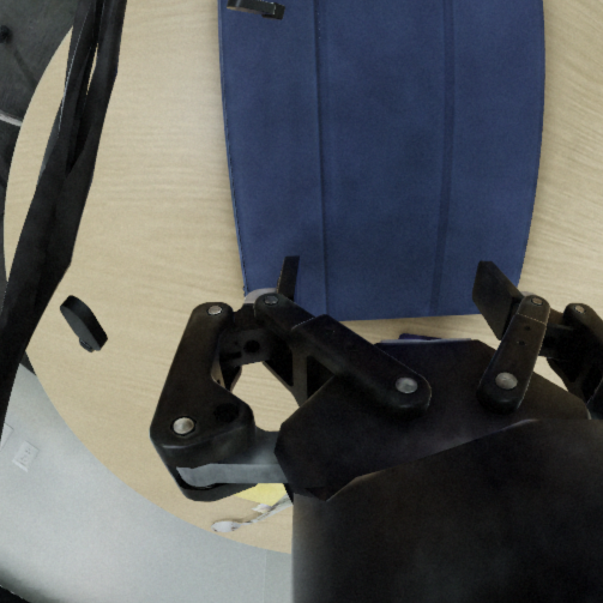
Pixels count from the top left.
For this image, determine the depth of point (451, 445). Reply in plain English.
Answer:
Point (451, 445) sits 65mm from the camera.
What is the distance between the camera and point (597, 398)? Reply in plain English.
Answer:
Measured from the camera, point (597, 398) is 71mm away.
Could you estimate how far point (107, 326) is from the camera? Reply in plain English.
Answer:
In this image, the depth of point (107, 326) is roughly 275mm.
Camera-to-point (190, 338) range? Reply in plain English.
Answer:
Measured from the camera, point (190, 338) is 97mm away.
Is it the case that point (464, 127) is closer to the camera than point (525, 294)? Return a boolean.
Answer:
False
